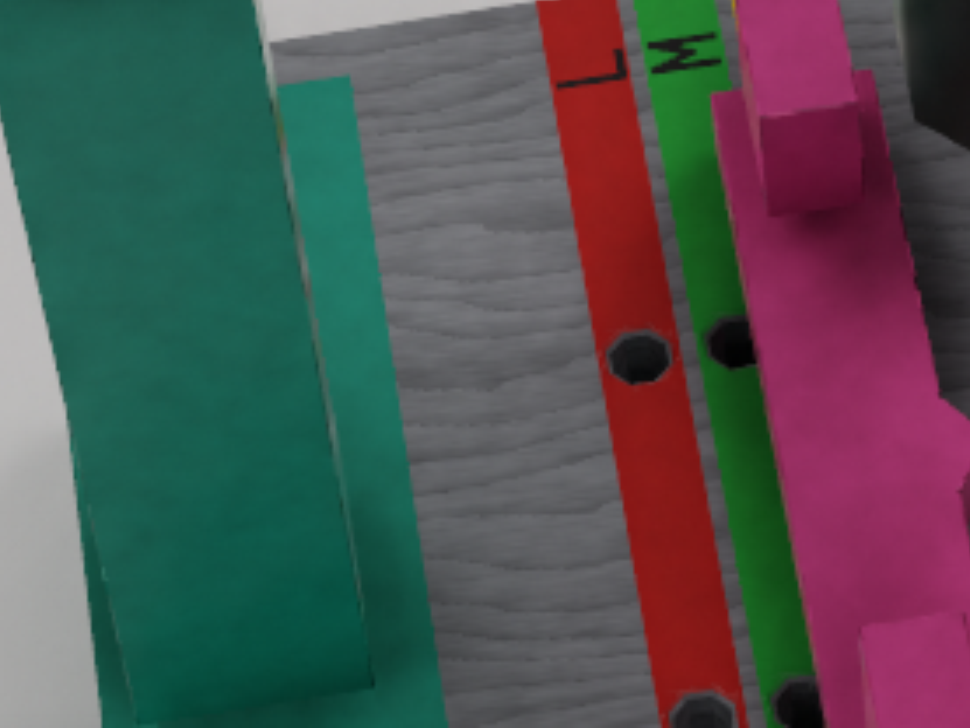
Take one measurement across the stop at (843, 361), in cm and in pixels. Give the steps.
Physical size ≈ 2.0 cm
Endpoints: (760, 378), (930, 345)
Apparent size = √((930 - 760)² + (378 - 345)²) = 173 px
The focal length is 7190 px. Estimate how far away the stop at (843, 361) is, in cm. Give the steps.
Depth = focal length × physical size / apparent size = 7190 × 2.0 / 173 = 83.1 cm
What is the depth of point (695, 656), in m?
0.835
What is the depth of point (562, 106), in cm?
88.7
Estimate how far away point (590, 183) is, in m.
0.879
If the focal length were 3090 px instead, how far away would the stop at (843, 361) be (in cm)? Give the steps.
Depth = focal length × physical size / apparent size = 3090 × 2.0 / 173 = 35.7 cm
